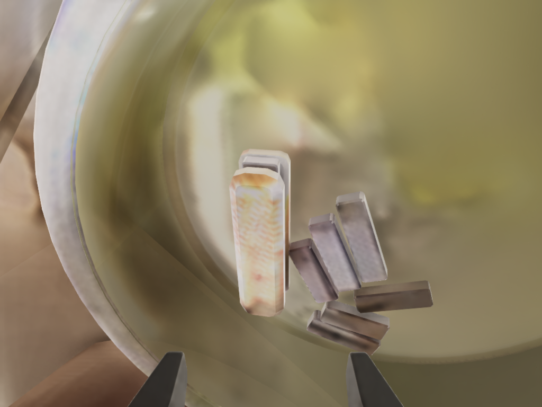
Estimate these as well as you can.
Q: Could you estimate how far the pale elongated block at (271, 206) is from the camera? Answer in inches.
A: 4.8 in, roughly.
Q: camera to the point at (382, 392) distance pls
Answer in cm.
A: I'd say 9.0 cm.
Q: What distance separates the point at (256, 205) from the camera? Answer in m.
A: That's 0.123 m.
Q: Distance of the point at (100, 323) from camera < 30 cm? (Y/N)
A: Y
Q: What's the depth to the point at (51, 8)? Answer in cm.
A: 11.9 cm, roughly.
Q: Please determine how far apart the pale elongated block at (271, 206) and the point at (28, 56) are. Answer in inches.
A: Around 3.5 in, point to point.
